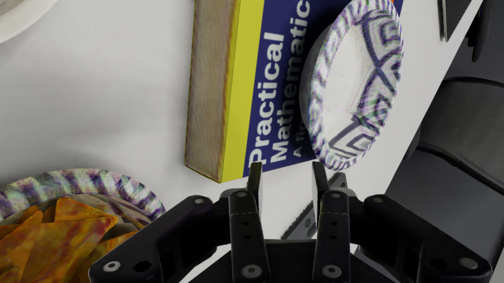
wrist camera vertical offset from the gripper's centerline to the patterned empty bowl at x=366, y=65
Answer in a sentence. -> I'd say 34 millimeters up.
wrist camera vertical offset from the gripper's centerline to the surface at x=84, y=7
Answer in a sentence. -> I'd say 91 millimeters up.
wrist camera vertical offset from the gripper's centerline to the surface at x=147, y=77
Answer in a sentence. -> I'd say 46 millimeters up.
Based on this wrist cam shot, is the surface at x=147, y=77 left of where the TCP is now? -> yes
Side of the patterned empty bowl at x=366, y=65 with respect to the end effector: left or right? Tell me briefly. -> Right, as far as I can tell.
